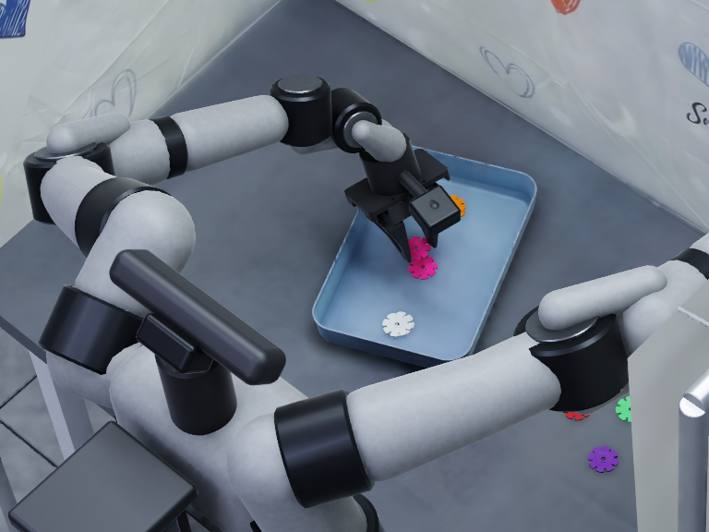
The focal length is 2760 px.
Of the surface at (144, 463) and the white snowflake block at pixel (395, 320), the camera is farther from the white snowflake block at pixel (395, 320).
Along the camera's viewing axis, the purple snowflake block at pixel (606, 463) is 2.91 meters out.
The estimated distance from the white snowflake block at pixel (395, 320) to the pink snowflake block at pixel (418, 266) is 0.08 meters.
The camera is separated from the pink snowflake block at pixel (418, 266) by 3.08 meters.
